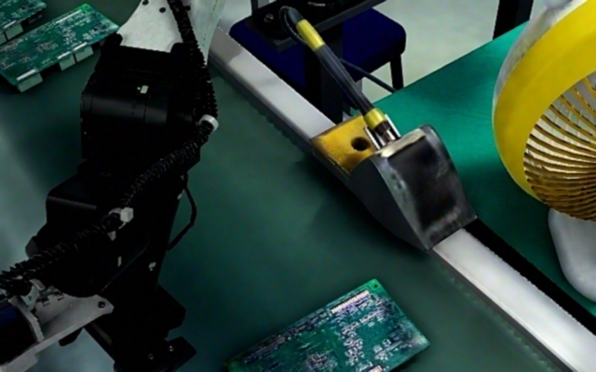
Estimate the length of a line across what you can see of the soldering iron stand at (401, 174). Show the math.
Physical span ≈ 10.4 cm
Edges: (367, 208), (440, 136)
Apparent span = sqrt((440 - 367)^2 + (208 - 136)^2) = 103 px
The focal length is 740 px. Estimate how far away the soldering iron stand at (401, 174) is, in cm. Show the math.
Depth = focal length * physical span / apparent span = 740 * 10.4 / 103 = 74.7 cm
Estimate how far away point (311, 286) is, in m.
0.725
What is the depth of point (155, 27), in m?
0.541
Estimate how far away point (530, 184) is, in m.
0.679
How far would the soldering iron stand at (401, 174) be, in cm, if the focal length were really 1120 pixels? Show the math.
Depth = focal length * physical span / apparent span = 1120 * 10.4 / 103 = 113.1 cm
